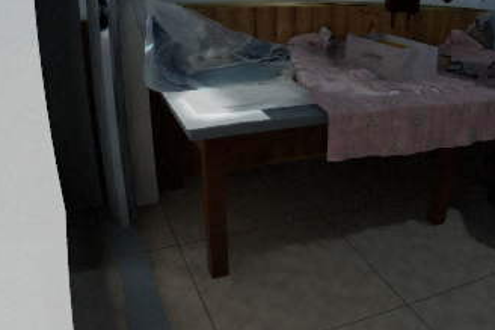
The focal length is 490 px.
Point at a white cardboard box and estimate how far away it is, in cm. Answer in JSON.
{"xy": [393, 65], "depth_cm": 176.7}
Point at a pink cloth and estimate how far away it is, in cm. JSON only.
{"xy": [375, 121], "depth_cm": 149.9}
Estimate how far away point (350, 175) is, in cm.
233.9
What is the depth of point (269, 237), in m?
1.85
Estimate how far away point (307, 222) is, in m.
1.95
